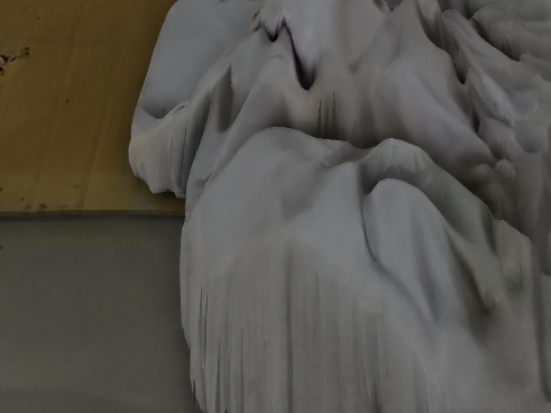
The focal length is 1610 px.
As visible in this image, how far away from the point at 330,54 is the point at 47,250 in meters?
0.17

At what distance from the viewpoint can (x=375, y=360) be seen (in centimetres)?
70.1

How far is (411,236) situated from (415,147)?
43mm

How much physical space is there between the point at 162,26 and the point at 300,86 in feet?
0.49

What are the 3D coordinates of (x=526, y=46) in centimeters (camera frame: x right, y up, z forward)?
(12.5, 8.0, 80.4)

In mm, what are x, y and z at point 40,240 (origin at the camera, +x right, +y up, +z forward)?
(-117, -17, 808)

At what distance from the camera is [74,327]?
2.545ft

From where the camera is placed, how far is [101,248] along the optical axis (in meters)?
0.80

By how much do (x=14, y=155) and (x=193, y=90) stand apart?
99mm

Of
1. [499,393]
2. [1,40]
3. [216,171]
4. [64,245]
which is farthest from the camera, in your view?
[1,40]

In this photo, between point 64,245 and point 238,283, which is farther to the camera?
point 64,245

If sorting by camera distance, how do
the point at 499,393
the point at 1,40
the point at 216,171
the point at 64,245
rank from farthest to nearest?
the point at 1,40 > the point at 64,245 > the point at 216,171 > the point at 499,393

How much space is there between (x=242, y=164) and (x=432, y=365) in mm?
126

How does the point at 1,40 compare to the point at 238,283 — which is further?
the point at 1,40

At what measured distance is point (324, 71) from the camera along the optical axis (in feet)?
2.46

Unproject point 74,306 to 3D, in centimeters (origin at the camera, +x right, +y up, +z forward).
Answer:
(-9.7, -4.9, 78.2)

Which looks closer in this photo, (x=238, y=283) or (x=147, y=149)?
(x=238, y=283)

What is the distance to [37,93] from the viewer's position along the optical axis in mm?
853

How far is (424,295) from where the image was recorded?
707mm

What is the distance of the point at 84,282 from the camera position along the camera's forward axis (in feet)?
2.59

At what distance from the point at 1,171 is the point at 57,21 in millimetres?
102

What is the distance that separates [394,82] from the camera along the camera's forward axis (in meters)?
0.76

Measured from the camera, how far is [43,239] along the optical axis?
80.8 centimetres
